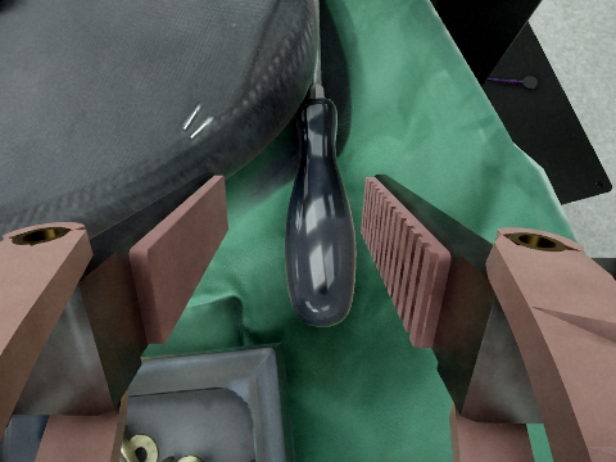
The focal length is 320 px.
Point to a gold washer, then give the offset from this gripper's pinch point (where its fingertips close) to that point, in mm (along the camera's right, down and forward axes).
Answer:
(152, 444), offset (-71, 113, 43)

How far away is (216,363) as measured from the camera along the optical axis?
0.125 m

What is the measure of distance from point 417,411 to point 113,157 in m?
0.177

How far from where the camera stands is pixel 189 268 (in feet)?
0.229

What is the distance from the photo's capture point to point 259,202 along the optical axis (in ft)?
0.577

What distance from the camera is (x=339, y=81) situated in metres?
0.185

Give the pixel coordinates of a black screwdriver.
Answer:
(318, 275)

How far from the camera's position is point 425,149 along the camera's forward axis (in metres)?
0.173

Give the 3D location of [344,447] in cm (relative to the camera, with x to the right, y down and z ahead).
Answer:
(1.7, 10.0, 14.9)

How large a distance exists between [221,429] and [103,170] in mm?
131

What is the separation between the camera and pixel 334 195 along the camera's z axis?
0.469 ft

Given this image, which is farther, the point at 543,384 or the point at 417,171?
the point at 417,171

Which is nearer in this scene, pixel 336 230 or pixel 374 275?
pixel 336 230

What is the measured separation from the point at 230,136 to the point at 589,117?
123.6 centimetres

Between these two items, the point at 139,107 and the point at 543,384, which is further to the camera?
the point at 139,107

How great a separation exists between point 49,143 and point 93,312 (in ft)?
0.446

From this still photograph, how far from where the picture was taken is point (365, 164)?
0.174 m

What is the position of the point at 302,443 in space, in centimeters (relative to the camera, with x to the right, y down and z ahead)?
(-0.3, 10.0, 15.1)

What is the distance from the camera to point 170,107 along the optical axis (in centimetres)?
13.4
